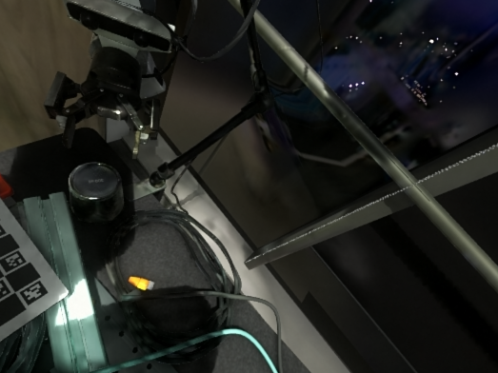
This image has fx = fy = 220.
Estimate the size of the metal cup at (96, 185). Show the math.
Real size ≈ 9.0 cm
Endpoints: (95, 162), (98, 224)
Apparent size = √((98 − 95)² + (224 − 162)²) = 62 px
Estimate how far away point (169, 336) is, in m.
0.272
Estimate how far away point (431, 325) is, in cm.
76.7
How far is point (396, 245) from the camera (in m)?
0.724
